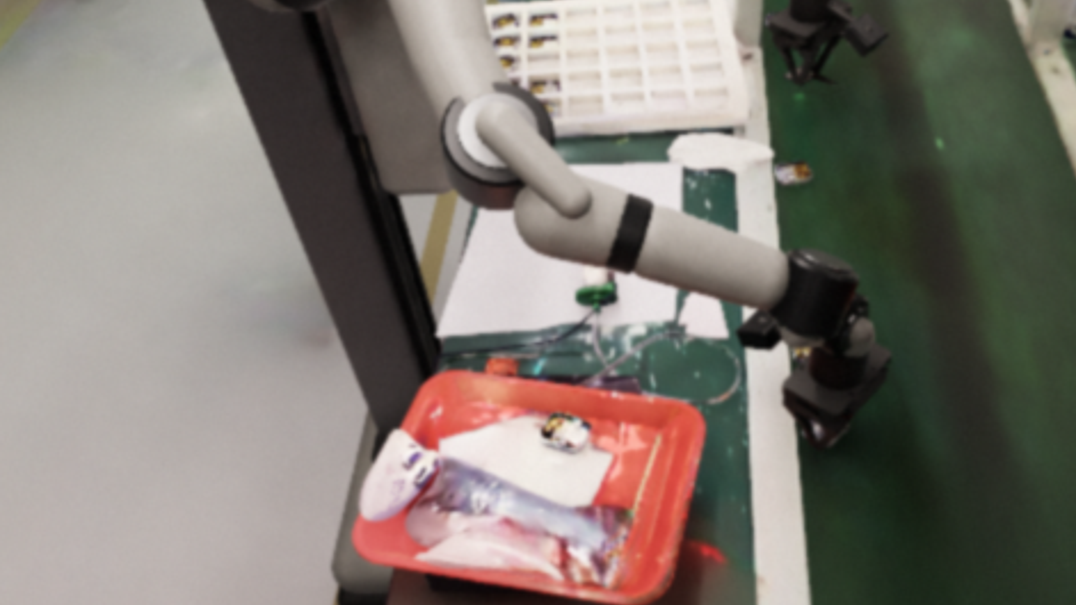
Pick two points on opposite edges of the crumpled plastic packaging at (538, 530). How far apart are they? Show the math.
Real span ≈ 19.3 cm
Edges: (422, 496), (621, 555)
Span in the image = √((621 - 422)² + (555 - 496)²) = 208 px
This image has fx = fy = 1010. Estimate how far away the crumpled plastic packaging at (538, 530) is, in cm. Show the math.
Distance = focal length × real span / span in the image = 1010 × 19.3 / 208 = 93.7 cm
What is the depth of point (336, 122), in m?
1.181
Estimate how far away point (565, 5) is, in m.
1.606
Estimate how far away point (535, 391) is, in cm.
99.5
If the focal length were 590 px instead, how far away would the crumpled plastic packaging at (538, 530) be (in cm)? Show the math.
Distance = focal length × real span / span in the image = 590 × 19.3 / 208 = 54.7 cm
